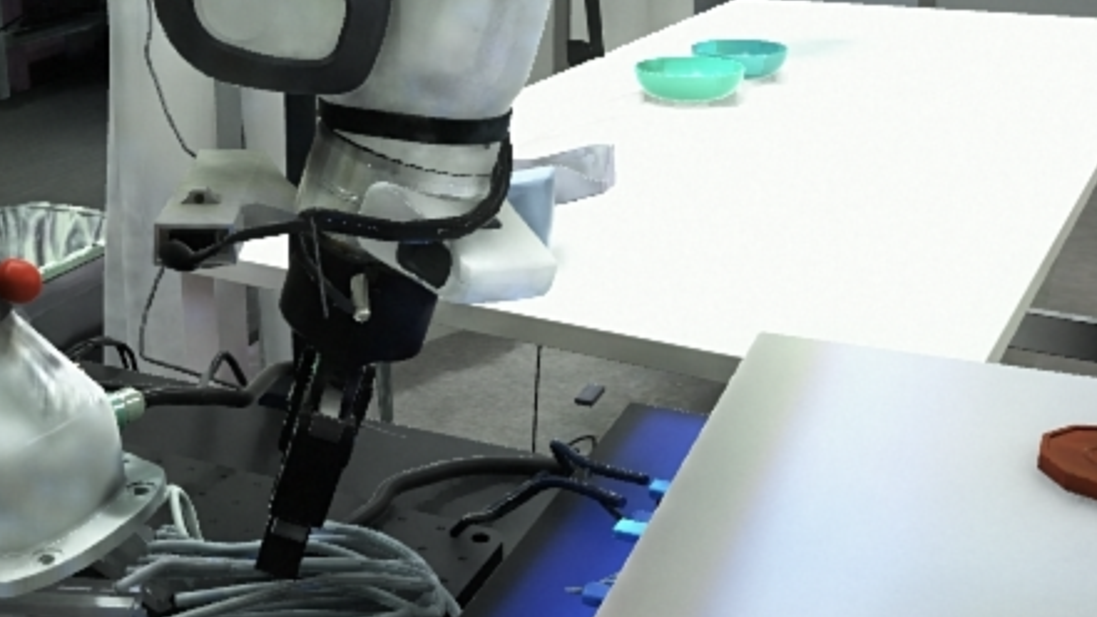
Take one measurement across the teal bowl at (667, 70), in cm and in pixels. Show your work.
Actual size ~ 14.1 cm
Edge pixels: (637, 78), (743, 78)
Apparent size = 743 - 637 = 106 px
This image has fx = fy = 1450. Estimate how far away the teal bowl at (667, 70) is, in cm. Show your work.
Depth = focal length * actual size / apparent size = 1450 * 14.1 / 106 = 192.9 cm
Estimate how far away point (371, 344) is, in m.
0.68
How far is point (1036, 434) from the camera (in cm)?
67.4
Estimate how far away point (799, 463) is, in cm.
65.2
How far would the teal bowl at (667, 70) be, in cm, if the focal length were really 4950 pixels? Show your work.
Depth = focal length * actual size / apparent size = 4950 * 14.1 / 106 = 658.4 cm
